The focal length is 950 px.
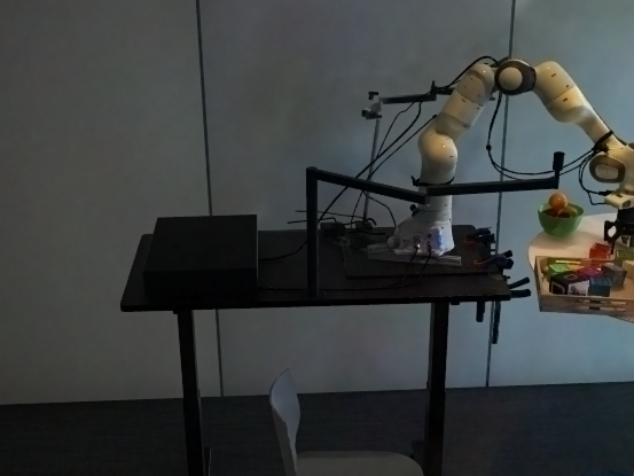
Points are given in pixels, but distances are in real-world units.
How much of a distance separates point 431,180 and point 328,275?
451mm

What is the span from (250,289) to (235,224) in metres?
0.396

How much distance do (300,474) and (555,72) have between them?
58.84 inches

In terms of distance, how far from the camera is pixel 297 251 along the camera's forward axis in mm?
3192

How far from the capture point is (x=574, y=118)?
2.930 meters

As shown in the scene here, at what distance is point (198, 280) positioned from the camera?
293.5 cm

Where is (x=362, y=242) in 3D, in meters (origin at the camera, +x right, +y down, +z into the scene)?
(0.160, 0.016, 3.319)

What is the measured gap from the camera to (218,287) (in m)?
2.948

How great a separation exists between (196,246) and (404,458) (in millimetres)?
989

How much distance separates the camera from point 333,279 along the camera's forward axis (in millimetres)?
3065

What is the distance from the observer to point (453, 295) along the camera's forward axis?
9.667ft

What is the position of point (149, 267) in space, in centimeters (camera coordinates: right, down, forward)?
(-52.2, 9.3, 294.2)

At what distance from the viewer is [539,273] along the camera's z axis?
9.437 ft

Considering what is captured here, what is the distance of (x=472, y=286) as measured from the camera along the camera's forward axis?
300.8cm

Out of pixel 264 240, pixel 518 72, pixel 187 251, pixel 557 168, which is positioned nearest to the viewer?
pixel 557 168

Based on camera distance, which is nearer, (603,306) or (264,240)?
(603,306)

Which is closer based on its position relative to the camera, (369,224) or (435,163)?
(435,163)
